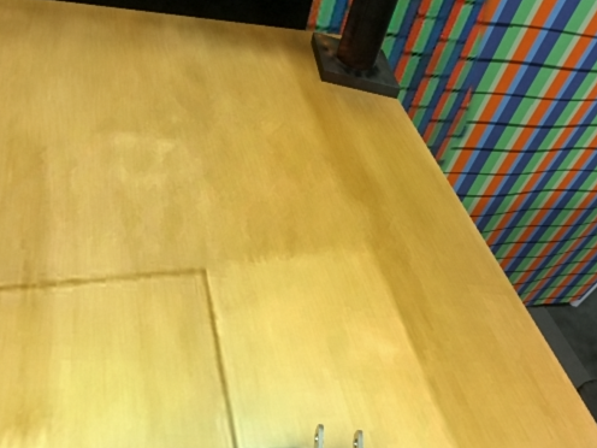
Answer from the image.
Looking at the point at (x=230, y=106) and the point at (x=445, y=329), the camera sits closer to the point at (x=445, y=329).
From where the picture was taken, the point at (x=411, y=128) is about 32.5 cm away.
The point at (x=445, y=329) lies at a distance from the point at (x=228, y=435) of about 10.1 cm.
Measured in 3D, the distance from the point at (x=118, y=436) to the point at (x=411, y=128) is 23.9 cm.
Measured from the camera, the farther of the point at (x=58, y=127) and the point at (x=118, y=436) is the point at (x=58, y=127).
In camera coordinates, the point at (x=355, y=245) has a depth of 24.3 cm.
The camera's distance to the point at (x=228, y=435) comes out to 17.0 cm.
